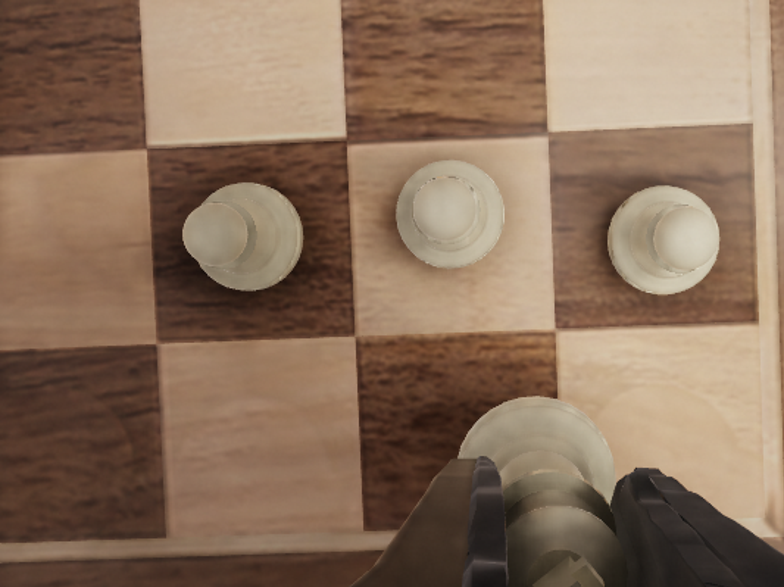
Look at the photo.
- Is the white pawn seen at column 447, row 194 less than 6 cm from the gripper's fingertips?
- yes
